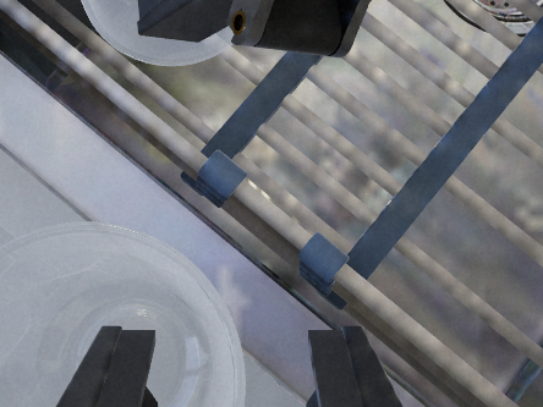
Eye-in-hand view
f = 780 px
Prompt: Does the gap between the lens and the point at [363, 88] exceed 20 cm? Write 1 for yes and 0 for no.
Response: 1

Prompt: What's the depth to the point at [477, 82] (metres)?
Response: 0.498

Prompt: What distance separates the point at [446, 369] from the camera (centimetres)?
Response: 27.6

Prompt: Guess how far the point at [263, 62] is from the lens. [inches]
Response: 19.3

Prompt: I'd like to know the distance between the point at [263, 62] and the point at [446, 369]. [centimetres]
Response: 26.8

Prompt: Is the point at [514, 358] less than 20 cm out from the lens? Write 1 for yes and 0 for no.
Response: 0

